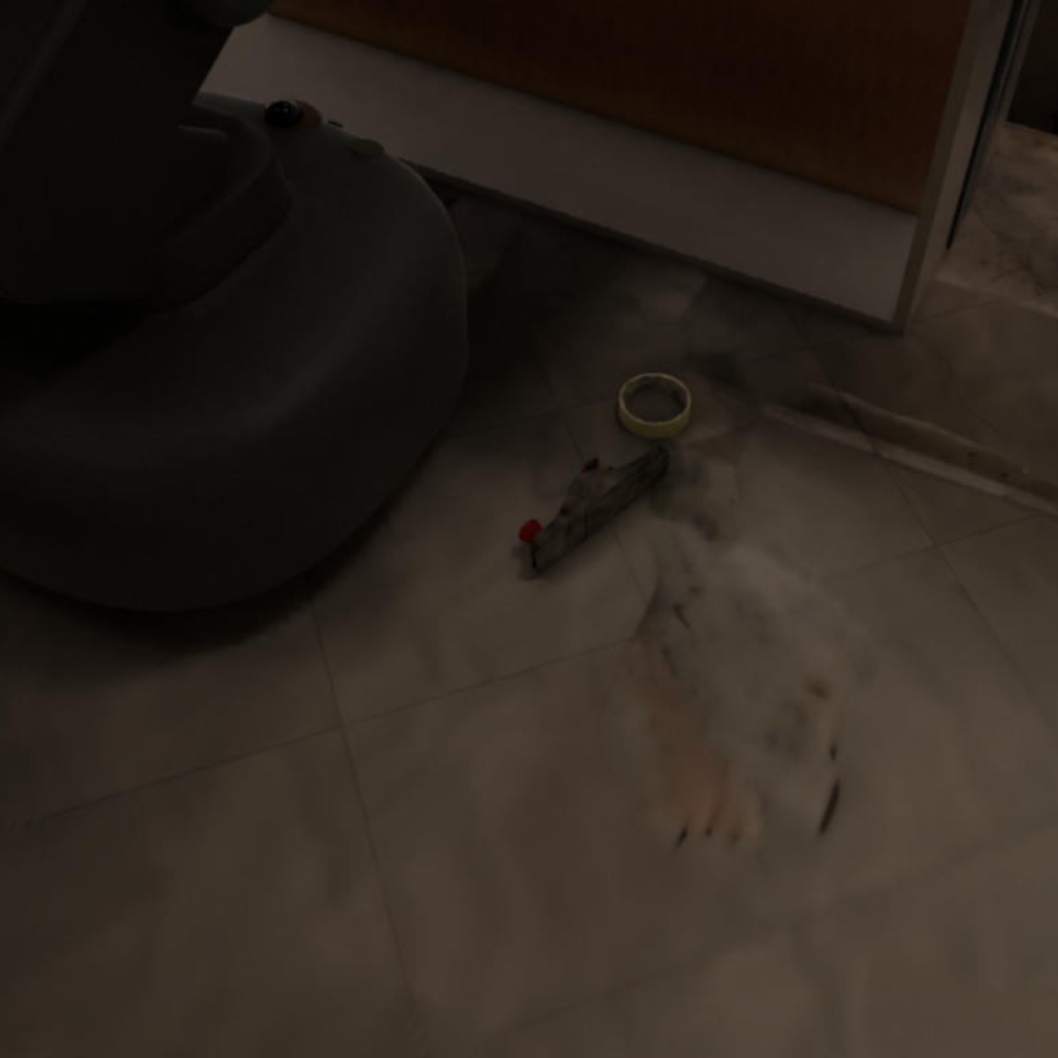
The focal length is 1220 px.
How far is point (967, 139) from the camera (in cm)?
140.6
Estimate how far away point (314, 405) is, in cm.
108.8
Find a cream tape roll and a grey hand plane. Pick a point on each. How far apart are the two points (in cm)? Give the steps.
Cream tape roll: pixel (672, 387), depth ≈ 144.6 cm
Grey hand plane: pixel (595, 495), depth ≈ 128.3 cm
Gap across the image ≈ 15.5 cm
Depth gap = 144.6 − 128.3 = 16.3 cm
Distance = √(gap across the image² + depth gap²) = √(15.5² + 16.3²) = 22.5 cm
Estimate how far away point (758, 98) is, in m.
1.623
